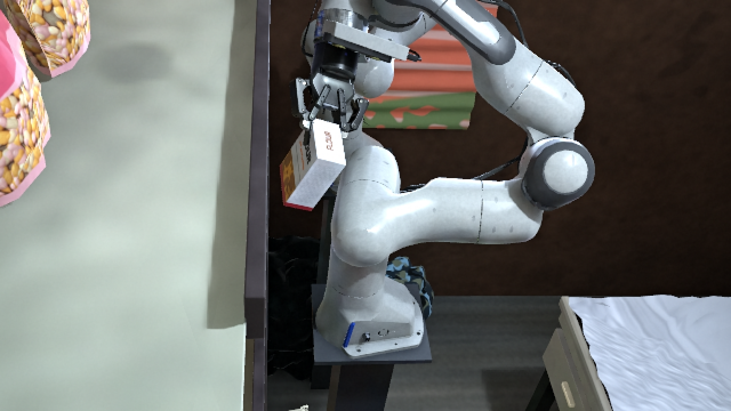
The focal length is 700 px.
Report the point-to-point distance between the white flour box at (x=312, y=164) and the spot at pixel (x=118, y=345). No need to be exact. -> about 29 in
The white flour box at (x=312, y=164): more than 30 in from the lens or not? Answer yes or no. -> yes
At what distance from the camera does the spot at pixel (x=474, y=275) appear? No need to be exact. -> about 106 in
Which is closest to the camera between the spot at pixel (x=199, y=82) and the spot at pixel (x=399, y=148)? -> the spot at pixel (x=199, y=82)
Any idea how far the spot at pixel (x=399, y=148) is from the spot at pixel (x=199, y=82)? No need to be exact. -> about 66 in
